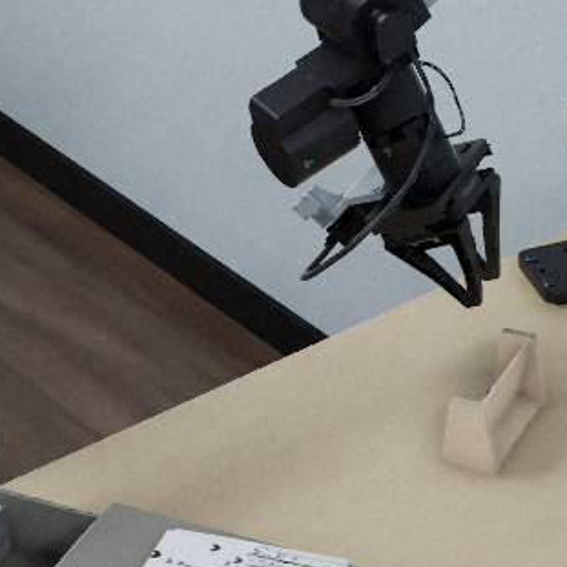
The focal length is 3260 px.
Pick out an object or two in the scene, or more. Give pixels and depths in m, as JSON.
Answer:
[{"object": "card holder", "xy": [513, 400], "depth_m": 2.489}, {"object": "grey box", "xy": [48, 551], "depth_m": 2.337}]

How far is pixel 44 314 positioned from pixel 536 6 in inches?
37.93

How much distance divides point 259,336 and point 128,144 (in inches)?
12.03

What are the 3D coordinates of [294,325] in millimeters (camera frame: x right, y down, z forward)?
(13, 49, 3834)

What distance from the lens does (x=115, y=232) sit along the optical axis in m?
4.107

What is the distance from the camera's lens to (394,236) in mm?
2396

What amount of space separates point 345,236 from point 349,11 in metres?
0.225

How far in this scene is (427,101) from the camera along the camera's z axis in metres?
2.337

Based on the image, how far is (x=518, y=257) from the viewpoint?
2.638 metres

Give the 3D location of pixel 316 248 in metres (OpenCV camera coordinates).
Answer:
(0.038, -0.040, 3.752)

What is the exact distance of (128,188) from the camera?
13.325ft

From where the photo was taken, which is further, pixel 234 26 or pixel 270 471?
pixel 234 26

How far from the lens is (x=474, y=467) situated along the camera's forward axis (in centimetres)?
241.8

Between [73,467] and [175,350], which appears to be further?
[175,350]

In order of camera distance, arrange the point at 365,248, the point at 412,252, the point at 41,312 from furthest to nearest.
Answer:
the point at 41,312
the point at 365,248
the point at 412,252

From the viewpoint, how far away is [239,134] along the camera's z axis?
3796 mm

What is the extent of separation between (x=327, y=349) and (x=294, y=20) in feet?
3.613

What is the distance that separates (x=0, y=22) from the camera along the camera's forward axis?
4173mm
